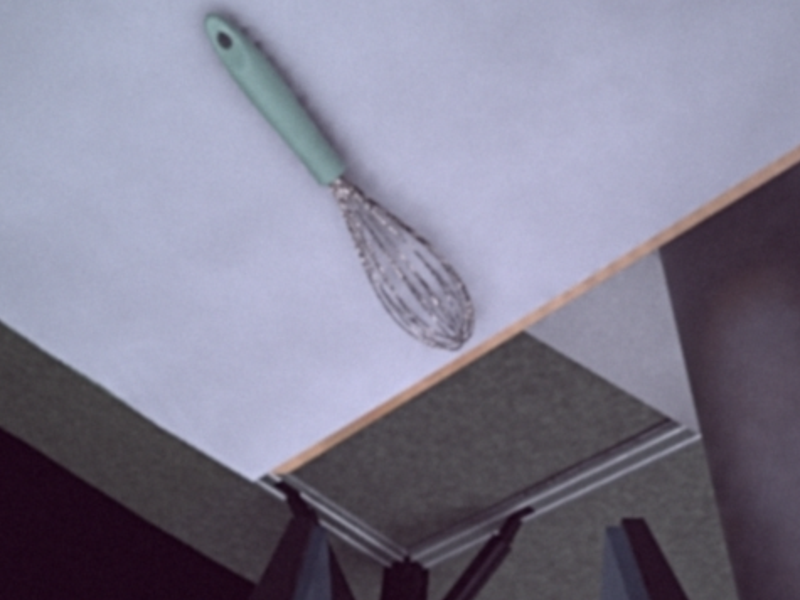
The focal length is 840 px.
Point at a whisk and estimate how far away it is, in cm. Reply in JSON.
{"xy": [255, 71], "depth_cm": 52.6}
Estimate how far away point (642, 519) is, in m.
0.148
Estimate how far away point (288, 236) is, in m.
0.634
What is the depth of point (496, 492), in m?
1.833
